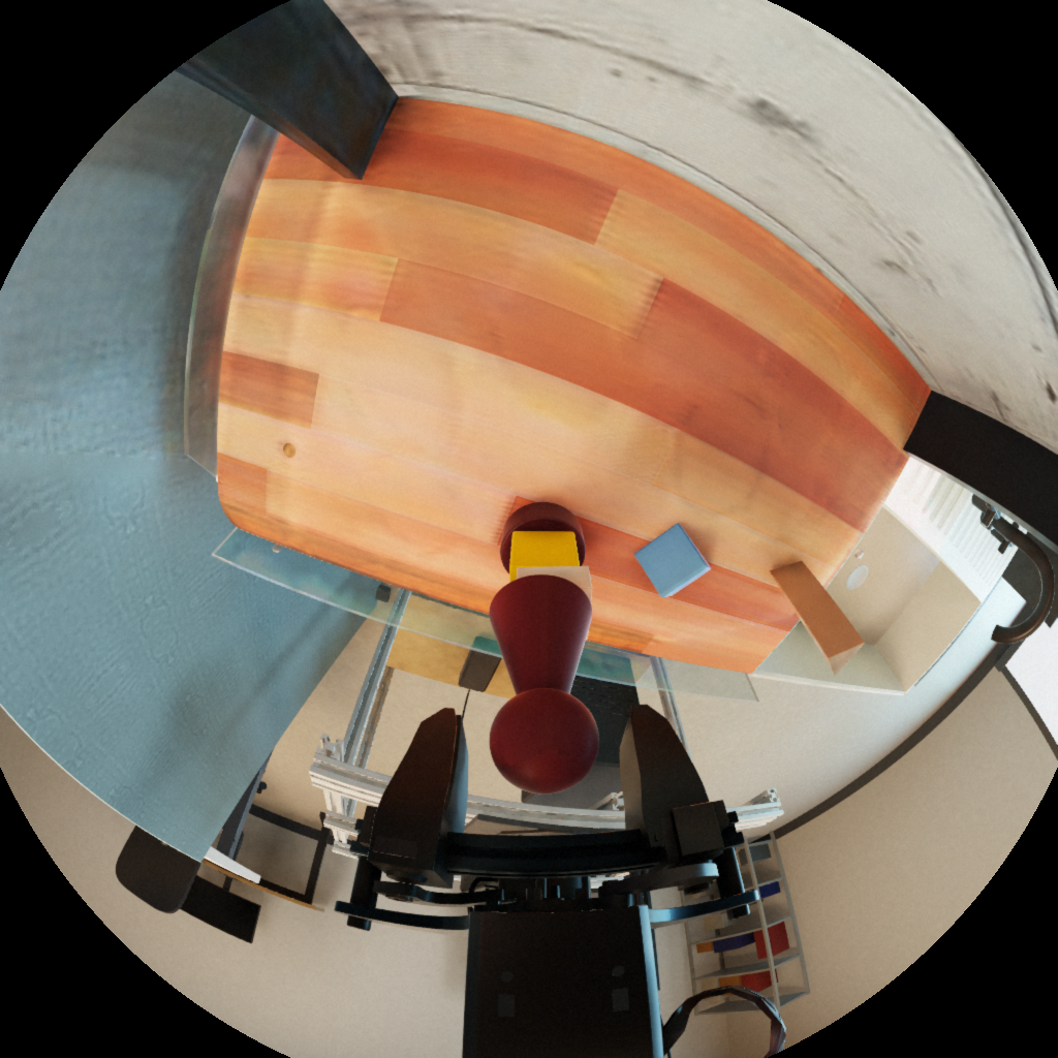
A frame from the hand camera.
The real width of the blue block at 664,559 is roughly 30 millimeters.
The yellow cube sits 171 millimeters from the camera.
